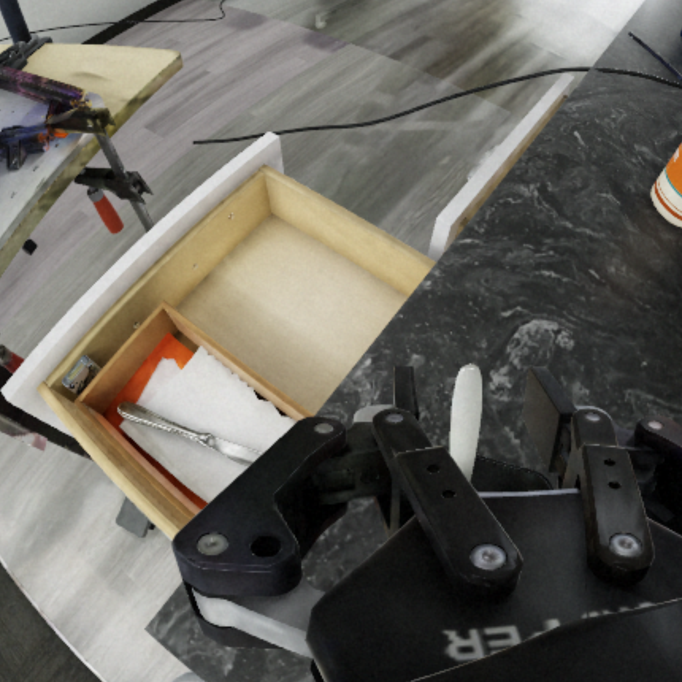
1. The utensil seen at <468, 408> — depth, in cm?
20.4 cm.
2. Can you estimate how far the white paper napkin seen at <211, 400> is from the utensil seen at <468, 408>, in cm?
35.1 cm.
3. How much is the distance from the orange napkin seen at <129, 394> to the surface at <360, 151>, in cm?
141.9 cm.
4. i need the depth for the white paper napkin seen at <211, 400>
Use cm.
49.2 cm.
5. Determine the additional camera distance of the orange napkin seen at <129, 394> over the surface at <636, 402>. Use cm.
15.7 cm.
6. What depth does the camera see the surface at <606, 281> at, in cm?
38.9 cm.
7. What's nearer the camera in this picture, the surface at <360, 151> or the surface at <19, 322>?
The surface at <19, 322>.
8. Please report the distance between the lens and the surface at <644, 10>. Use cm.
71.1 cm.
